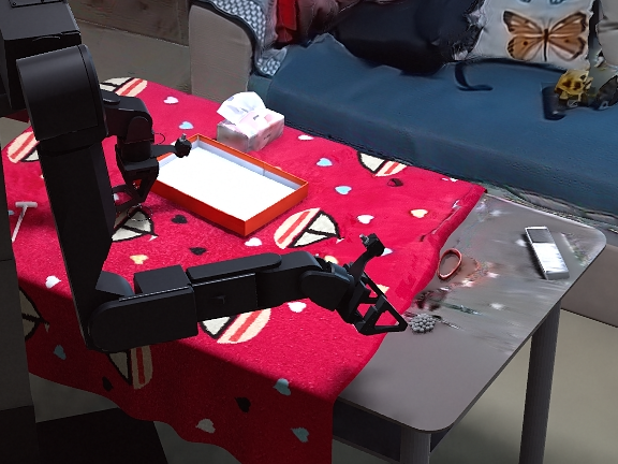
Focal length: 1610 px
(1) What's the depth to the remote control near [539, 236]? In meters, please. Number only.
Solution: 3.04
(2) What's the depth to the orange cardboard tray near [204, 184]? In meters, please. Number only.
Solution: 3.21
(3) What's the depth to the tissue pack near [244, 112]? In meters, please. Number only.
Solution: 3.32
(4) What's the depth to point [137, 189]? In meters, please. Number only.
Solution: 3.10
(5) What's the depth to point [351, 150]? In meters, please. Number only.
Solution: 3.33
